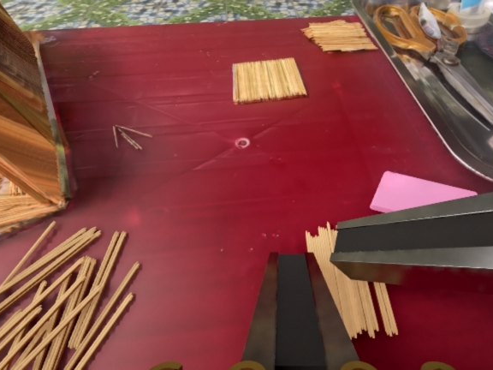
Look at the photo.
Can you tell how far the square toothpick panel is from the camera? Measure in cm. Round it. 26 centimeters
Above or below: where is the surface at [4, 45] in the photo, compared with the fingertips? above
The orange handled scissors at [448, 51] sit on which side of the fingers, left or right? right
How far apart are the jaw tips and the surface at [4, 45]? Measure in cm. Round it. 27 centimeters
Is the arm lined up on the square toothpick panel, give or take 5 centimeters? no
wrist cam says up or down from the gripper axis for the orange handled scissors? up
